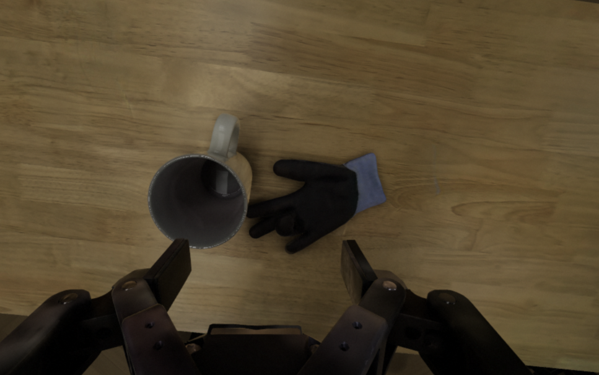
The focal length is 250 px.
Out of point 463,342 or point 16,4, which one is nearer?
point 463,342

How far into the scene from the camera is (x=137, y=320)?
0.070 meters

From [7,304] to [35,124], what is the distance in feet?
0.929

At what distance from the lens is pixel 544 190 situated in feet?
1.234

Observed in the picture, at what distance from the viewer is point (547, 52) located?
33.0 cm

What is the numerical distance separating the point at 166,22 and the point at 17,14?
0.173 meters

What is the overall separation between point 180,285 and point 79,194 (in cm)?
30.9

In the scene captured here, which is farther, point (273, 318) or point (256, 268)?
point (273, 318)

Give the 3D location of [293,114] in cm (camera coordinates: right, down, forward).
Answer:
(-1.1, -9.3, 31.6)

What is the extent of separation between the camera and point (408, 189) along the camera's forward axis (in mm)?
356

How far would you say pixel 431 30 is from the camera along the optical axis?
310 millimetres

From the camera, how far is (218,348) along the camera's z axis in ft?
0.234

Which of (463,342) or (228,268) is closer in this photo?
(463,342)

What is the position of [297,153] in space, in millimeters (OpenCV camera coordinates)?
(-6, -45, 329)

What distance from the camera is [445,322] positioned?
0.088 metres

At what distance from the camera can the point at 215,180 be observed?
31.7cm

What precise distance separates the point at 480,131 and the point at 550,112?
0.088 metres
